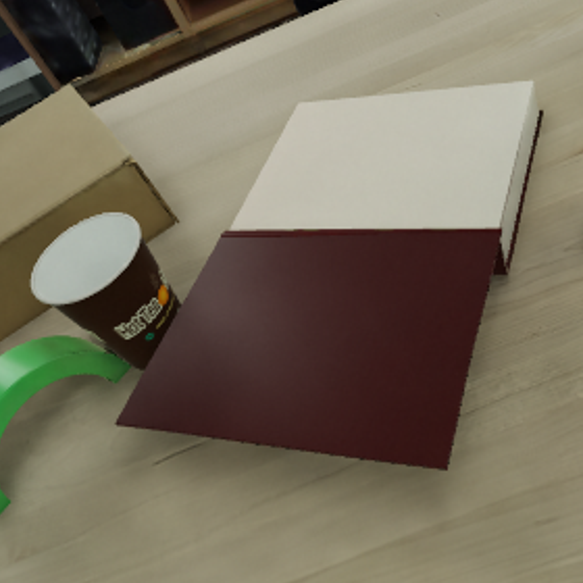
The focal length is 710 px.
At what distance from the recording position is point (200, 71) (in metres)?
0.917

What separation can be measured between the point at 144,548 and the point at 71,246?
0.777 ft

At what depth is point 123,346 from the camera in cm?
57.1

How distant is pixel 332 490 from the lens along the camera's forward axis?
464mm

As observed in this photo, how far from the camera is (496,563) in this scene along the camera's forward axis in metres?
0.394

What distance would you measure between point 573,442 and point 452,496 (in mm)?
80

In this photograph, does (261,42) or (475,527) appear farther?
(261,42)

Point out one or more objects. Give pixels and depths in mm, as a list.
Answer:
- paper cup [75, 275]: 591 mm
- hardcover book [382, 325]: 481 mm
- green arch [57, 359]: 560 mm

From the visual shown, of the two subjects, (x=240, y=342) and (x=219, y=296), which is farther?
(x=219, y=296)

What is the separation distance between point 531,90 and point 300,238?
0.785ft

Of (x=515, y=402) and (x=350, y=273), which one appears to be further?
(x=350, y=273)

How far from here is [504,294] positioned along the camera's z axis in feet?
1.668

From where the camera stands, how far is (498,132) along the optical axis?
0.571 m

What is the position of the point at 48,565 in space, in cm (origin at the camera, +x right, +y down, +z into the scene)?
(-16.3, 18.6, 51.6)

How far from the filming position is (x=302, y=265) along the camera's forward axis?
55.2 cm

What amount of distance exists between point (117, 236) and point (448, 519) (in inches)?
13.23

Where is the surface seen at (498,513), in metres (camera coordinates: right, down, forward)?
(0.122, 0.129, 0.411)

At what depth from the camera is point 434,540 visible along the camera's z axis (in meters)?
0.417
